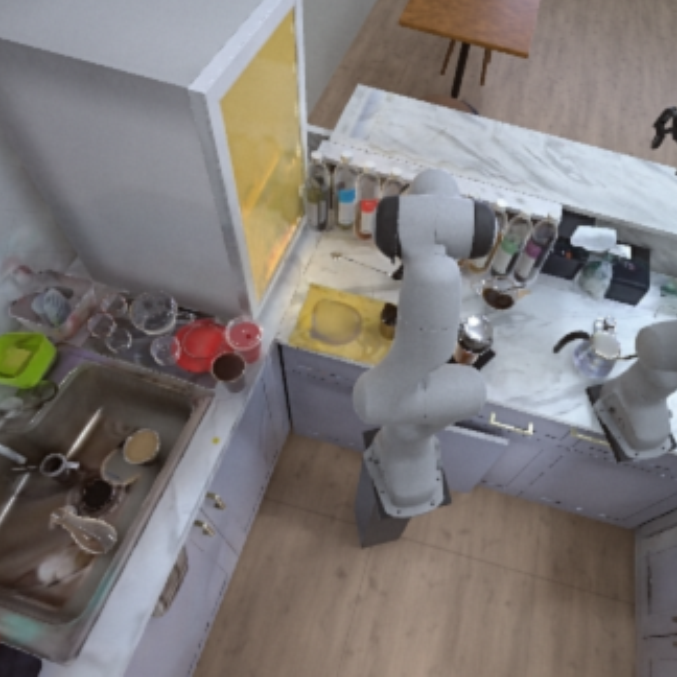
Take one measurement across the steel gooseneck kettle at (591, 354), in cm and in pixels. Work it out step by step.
Actual size: about 13.4 cm
Endpoints: (580, 371), (609, 332)
Size in the image = sqrt((609 - 580)^2 + (371 - 332)^2) = 49 px
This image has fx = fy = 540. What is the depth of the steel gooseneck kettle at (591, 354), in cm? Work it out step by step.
Distance = focal length * actual size / size in the image = 540 * 13.4 / 49 = 147.7 cm
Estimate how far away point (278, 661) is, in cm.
171.7
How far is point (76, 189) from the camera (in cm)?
115.6
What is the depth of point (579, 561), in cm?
201.0
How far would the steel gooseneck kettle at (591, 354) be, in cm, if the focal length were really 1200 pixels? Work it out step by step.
Distance = focal length * actual size / size in the image = 1200 * 13.4 / 49 = 328.2 cm
